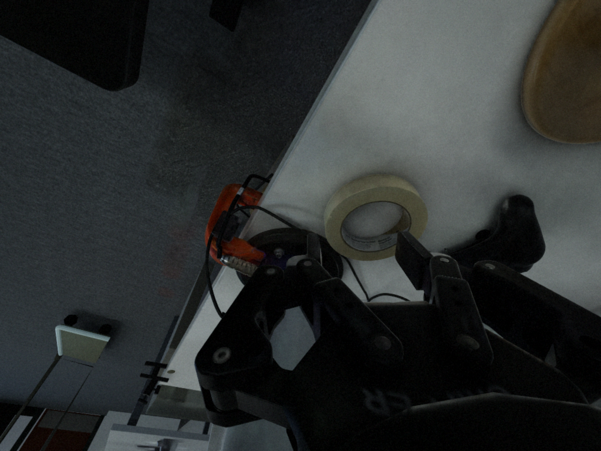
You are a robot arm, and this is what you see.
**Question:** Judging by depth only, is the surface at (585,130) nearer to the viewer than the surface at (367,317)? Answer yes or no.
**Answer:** no

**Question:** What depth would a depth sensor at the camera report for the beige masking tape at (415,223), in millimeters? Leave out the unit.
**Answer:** 275

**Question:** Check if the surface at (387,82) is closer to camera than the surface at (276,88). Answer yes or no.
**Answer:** yes

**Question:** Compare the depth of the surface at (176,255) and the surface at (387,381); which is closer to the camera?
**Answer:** surface at (387,381)

